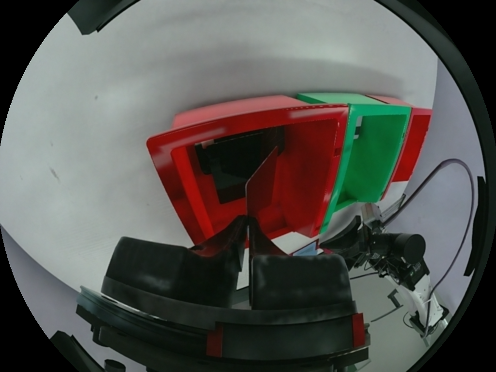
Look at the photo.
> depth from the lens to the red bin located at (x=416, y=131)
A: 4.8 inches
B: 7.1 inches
B
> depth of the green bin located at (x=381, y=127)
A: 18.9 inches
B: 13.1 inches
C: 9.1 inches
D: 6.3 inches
D
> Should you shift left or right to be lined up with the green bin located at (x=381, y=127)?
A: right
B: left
A
